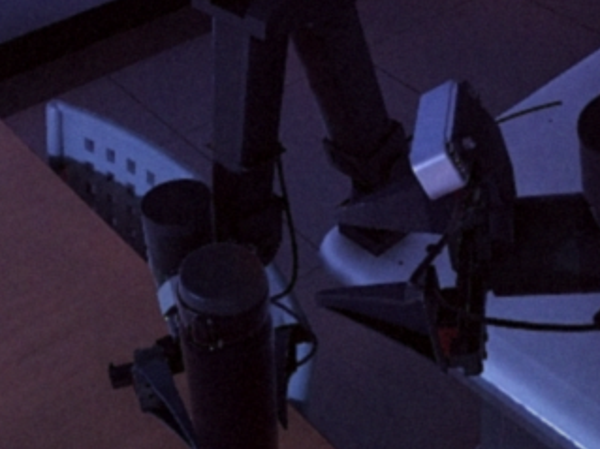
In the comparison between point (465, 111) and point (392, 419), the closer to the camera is point (465, 111).
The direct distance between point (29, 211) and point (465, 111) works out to 0.76 metres.
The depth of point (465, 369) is 0.51 metres.
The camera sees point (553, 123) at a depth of 1.25 metres.
